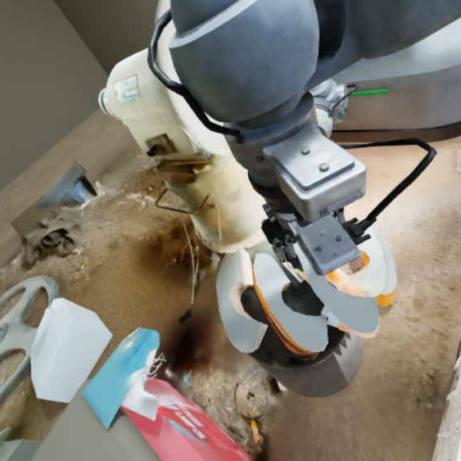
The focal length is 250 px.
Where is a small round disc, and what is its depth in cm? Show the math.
Location: (248, 398)
Opposite edges: (236, 398), (270, 398)
Size in pixels = 270 - 236 = 34 px
True size ~ 7.0 cm
Depth = focal length * true size / size in pixels = 250 * 7.0 / 34 = 51.5 cm
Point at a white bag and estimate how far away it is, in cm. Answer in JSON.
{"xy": [62, 336], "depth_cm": 62.6}
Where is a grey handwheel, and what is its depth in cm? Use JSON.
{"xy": [24, 336], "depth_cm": 84.1}
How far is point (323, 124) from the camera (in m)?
0.473
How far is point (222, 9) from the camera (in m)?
0.125
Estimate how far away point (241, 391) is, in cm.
50.6
